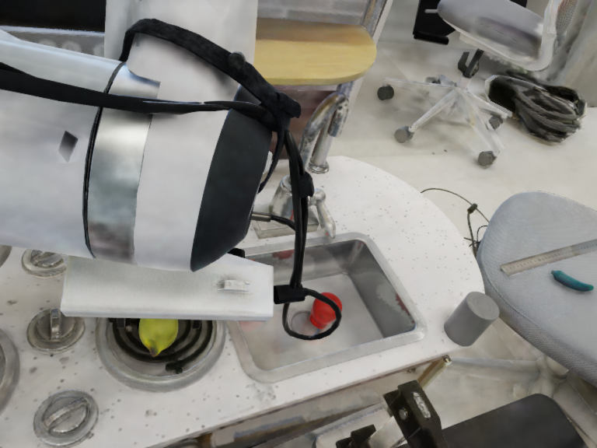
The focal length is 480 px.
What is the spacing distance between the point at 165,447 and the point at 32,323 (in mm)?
184

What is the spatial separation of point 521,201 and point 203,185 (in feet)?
3.356

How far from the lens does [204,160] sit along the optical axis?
0.645 ft

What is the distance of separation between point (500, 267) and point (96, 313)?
0.774m

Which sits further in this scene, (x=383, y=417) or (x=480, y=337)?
(x=480, y=337)

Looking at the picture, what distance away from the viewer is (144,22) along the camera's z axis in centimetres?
21.2

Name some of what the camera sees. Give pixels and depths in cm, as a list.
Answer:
- steel ruler (549, 258): 93.8 cm
- tap lever (317, 198): 67.2 cm
- chair (514, 29): 177.7 cm
- faucet (306, 142): 58.6 cm
- teal toy (587, 287): 88.7 cm
- stove knob (59, 418): 42.2 cm

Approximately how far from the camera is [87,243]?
8.26 inches

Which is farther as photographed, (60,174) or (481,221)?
(481,221)

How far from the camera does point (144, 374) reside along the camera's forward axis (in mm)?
474

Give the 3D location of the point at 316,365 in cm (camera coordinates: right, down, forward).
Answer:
(2.0, 15.9, 54.2)

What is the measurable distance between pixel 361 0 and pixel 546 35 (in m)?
1.448

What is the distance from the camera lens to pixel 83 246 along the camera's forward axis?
0.211m

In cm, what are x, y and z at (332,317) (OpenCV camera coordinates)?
(4.4, 12.3, 63.4)

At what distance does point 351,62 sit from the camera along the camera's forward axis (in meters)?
0.543

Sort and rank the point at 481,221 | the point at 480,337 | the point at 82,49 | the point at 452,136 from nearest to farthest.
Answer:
the point at 82,49, the point at 480,337, the point at 481,221, the point at 452,136

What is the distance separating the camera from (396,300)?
2.143 feet

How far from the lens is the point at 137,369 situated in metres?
0.481
